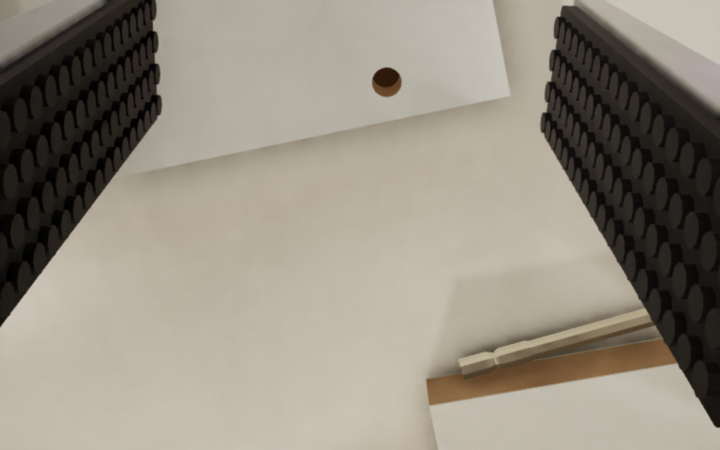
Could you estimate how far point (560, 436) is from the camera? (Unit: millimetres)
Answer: 238 mm
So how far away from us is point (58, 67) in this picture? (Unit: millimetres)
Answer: 84 mm
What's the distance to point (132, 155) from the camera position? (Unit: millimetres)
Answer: 197 mm
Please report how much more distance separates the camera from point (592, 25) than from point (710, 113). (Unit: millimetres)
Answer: 35 mm
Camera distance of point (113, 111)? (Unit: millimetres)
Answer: 103 mm
